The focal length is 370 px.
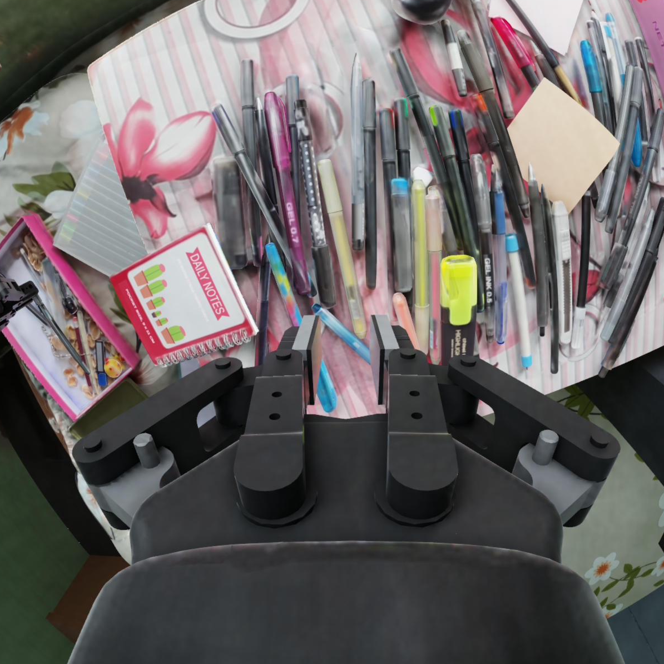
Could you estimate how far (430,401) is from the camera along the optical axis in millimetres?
80

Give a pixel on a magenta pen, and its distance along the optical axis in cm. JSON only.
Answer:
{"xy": [276, 119], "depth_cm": 22.1}

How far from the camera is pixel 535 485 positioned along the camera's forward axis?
6.8 centimetres

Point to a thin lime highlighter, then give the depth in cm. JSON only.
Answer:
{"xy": [421, 275], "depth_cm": 26.2}

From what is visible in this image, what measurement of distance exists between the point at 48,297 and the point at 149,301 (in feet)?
1.020

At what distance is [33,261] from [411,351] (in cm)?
57.8

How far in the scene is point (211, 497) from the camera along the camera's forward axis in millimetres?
62

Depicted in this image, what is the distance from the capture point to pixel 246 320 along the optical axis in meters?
0.278

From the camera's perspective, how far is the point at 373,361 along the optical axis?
0.142 m

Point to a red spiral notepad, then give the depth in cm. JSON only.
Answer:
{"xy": [197, 317], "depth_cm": 28.4}

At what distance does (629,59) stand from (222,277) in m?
0.402

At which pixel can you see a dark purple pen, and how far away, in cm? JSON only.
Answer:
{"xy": [260, 306], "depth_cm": 28.0}

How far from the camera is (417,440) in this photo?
0.211 feet

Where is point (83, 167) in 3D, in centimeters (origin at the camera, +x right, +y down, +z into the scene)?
(-35.4, -23.2, 40.2)

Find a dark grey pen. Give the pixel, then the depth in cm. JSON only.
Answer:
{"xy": [492, 136], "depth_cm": 22.1}

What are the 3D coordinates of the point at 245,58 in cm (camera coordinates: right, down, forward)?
(-6.3, -19.4, 20.7)

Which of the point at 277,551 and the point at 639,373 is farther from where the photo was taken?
the point at 639,373

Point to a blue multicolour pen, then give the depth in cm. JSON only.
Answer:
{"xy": [292, 306], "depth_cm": 27.2}

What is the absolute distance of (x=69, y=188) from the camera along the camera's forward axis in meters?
0.404

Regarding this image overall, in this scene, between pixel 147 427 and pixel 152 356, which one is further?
pixel 152 356

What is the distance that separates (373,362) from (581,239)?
236 millimetres

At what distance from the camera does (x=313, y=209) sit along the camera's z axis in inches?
9.68
